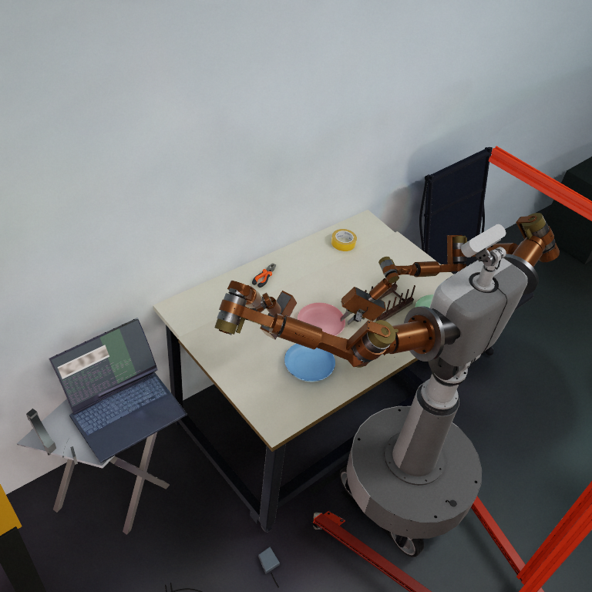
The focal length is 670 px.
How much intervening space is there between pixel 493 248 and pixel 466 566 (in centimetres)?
135.8

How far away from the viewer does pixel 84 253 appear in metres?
2.330

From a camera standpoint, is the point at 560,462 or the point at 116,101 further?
the point at 560,462

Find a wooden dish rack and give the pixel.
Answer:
[404, 303]

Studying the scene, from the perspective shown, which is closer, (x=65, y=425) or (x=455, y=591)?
(x=65, y=425)

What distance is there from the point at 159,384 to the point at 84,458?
39.5cm

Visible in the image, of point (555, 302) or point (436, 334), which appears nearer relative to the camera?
point (436, 334)

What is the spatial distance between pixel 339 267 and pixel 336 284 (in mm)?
115

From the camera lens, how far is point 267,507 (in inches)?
105.81

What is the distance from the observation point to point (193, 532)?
111.93 inches

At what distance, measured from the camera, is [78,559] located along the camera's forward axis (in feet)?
8.932

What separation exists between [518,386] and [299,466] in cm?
128.0

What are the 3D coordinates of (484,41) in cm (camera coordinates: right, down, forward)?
(85.0, -115.0, 303.5)

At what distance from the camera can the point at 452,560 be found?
285.3 centimetres

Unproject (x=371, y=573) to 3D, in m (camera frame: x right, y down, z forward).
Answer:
(0.314, 1.151, 2.784)

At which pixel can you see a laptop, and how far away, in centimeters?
(97, 381), 252.9 centimeters

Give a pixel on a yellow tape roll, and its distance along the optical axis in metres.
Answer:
(337, 245), 3.038 metres

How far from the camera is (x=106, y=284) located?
8.174ft

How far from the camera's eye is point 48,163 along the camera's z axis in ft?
6.643

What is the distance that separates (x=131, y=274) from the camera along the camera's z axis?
2540mm
